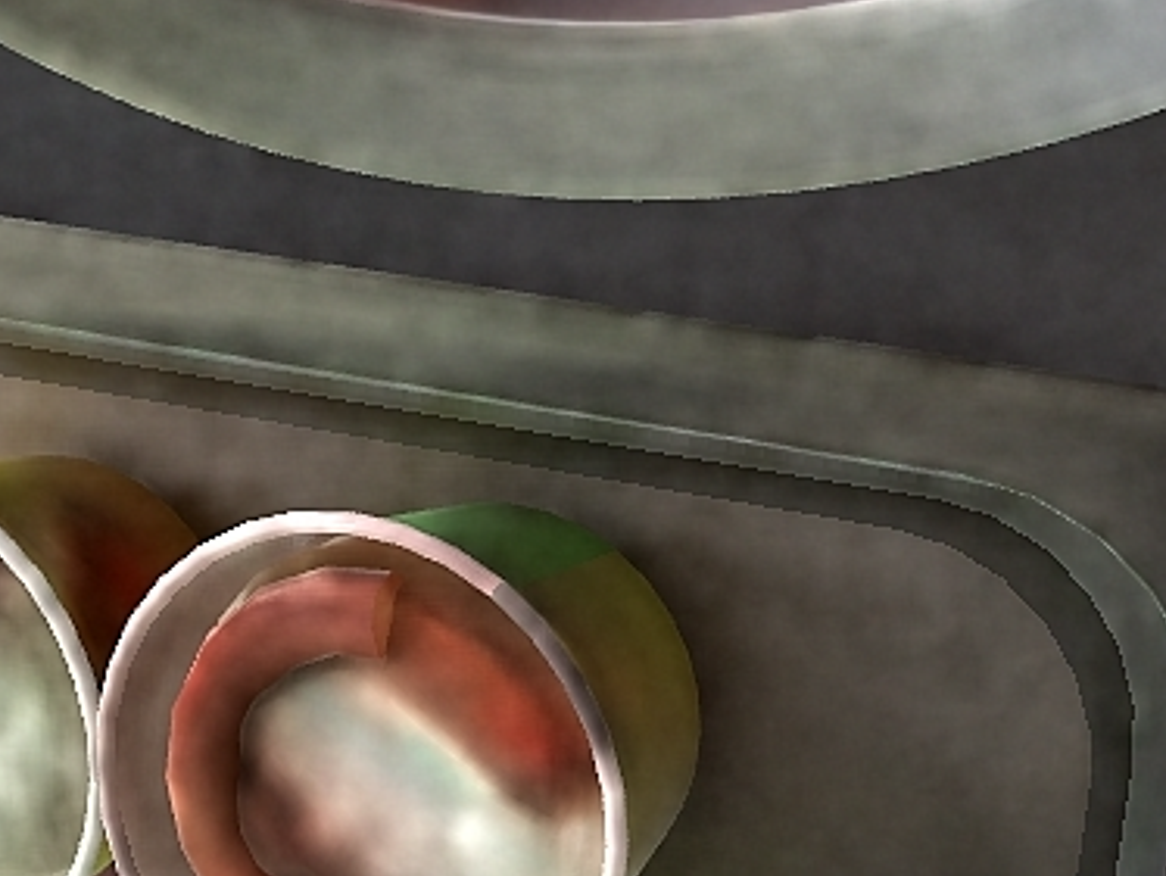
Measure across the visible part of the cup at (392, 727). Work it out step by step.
Physical span ≈ 9.4 cm
Edges: (97, 712), (698, 743)
Span in the image = √((698 − 97)² + (743 − 712)²) = 602 px
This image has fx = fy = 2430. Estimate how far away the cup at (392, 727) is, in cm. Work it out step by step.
Distance = focal length × physical span ÷ span in the image = 2430 × 9.4 ÷ 602 = 37.9 cm
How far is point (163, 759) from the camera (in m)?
0.388
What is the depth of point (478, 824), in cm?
36.0
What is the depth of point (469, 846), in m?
0.361
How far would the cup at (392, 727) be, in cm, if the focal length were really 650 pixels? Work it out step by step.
Distance = focal length × physical span ÷ span in the image = 650 × 9.4 ÷ 602 = 10.1 cm
